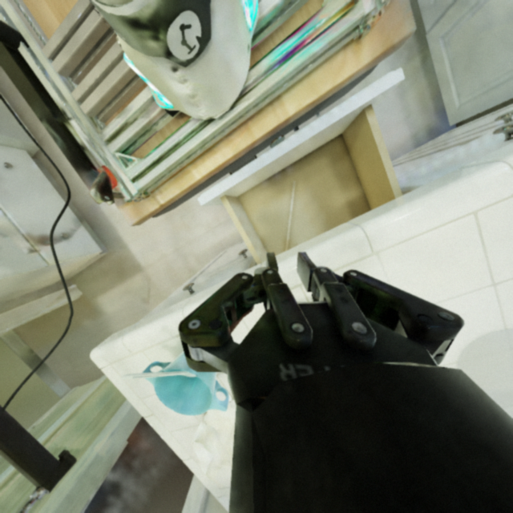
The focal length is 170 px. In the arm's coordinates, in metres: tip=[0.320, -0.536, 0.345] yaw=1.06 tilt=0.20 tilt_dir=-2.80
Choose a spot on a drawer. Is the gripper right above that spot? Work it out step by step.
Drawer: pixel (345, 139)
Spot straight below the gripper: (282, 226)
Offset right in the image ≈ 0.126 m
Offset up in the image ≈ 0.177 m
Image right, in the arm's axes = (cos(yaw), sin(yaw)) = (cos(1.06), sin(1.06)) = (0.489, 0.872)
Image up, in the arm's axes = (-sin(yaw), cos(yaw)) = (-0.872, 0.489)
Move = offset right × image right + offset up × image up = 0.126 × (0.489, 0.872) + 0.177 × (-0.872, 0.489) = (-0.093, 0.196) m
New position = tip + move = (0.320, -0.536) + (-0.093, 0.196) = (0.227, -0.340) m
Distance to move = √((-0.093)² + 0.196²) = 0.217 m
Lined up (within 0.02 m)? 0.217 ≥ 0.02, so no
